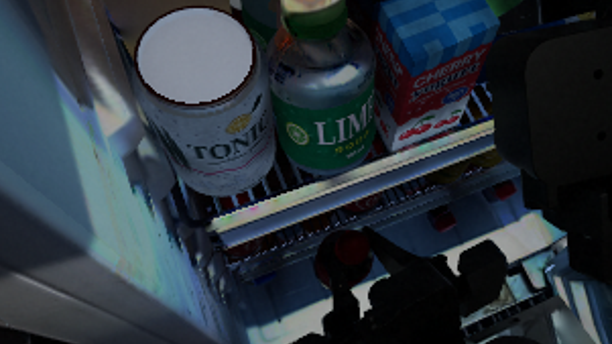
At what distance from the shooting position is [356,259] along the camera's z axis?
1.417 ft

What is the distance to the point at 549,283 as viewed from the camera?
2.688ft

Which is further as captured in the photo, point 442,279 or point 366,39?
point 442,279

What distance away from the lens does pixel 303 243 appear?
565mm

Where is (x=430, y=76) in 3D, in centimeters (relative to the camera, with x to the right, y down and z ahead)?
(6.1, -4.7, 26.2)

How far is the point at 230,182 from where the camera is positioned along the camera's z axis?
0.983 ft

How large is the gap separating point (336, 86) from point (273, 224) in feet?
0.34

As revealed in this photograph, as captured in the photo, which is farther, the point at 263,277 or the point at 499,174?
the point at 263,277

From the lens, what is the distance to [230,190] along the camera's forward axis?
31.0 cm

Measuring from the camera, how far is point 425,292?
32.6cm

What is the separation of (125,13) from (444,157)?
0.654 ft

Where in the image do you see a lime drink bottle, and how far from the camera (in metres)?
[320, 139], 0.286 metres

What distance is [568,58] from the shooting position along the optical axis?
0.525 ft

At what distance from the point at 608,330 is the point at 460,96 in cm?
61.7

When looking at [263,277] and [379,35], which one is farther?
[263,277]

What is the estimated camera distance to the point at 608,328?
2.436 ft

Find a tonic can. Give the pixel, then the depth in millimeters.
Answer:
(210, 88), 238 millimeters

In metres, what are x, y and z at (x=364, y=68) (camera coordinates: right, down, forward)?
(0.029, -0.050, 0.262)

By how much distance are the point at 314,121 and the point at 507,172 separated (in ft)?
1.31
